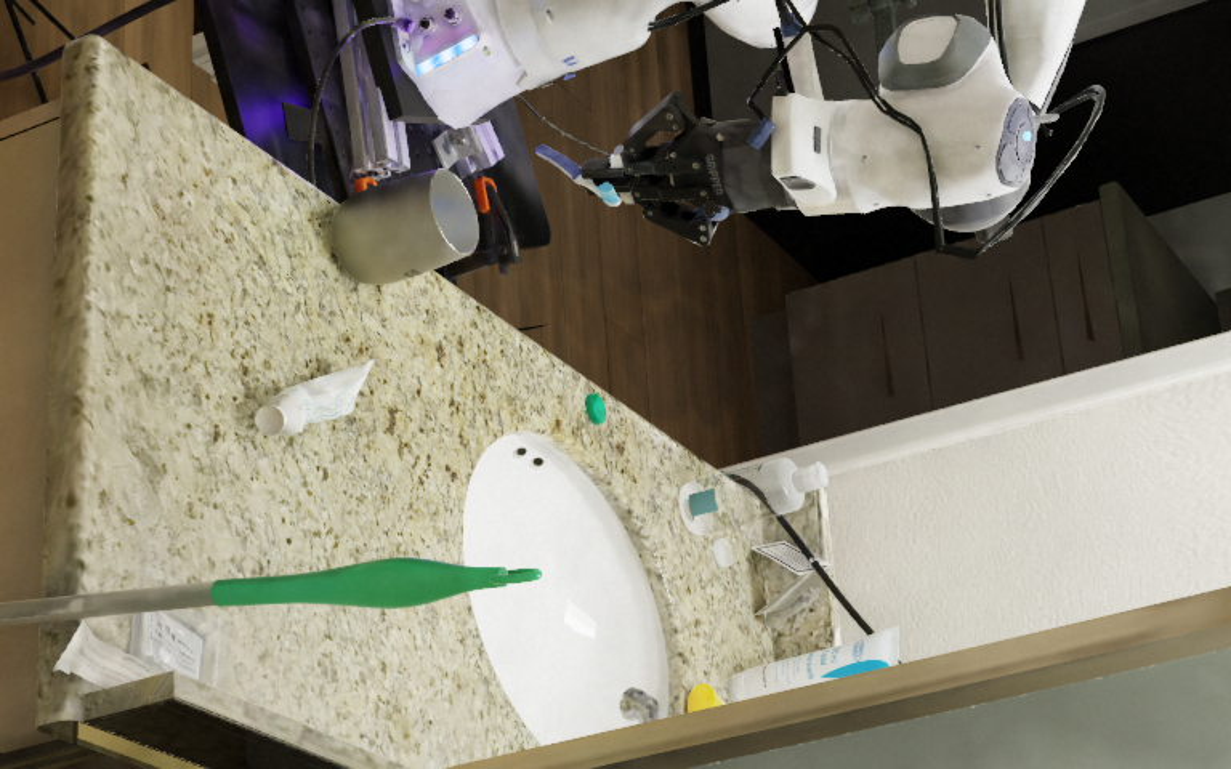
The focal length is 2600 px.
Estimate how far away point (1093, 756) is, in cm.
205.5
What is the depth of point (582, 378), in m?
2.66
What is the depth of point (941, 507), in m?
2.89
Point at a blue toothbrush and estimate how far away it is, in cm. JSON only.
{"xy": [613, 197], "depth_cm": 202.8}
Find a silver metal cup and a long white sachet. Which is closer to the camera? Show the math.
Silver metal cup: at (443, 221), depth ~ 231.6 cm
Long white sachet: at (85, 651), depth ~ 182.3 cm
Comparison: 182.3 < 231.6
Answer: long white sachet
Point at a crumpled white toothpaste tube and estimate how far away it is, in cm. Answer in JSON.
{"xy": [311, 398], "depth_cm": 212.5}
